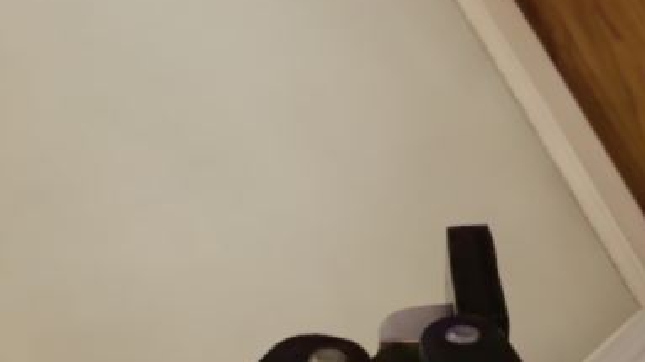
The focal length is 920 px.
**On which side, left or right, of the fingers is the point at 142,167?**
Left.

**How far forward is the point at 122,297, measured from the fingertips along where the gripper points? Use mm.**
296 mm.

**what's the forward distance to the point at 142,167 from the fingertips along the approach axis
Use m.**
0.378 m.

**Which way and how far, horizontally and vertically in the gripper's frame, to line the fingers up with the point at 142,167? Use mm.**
198 mm to the left, 108 mm down.

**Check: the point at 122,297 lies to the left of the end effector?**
Yes.

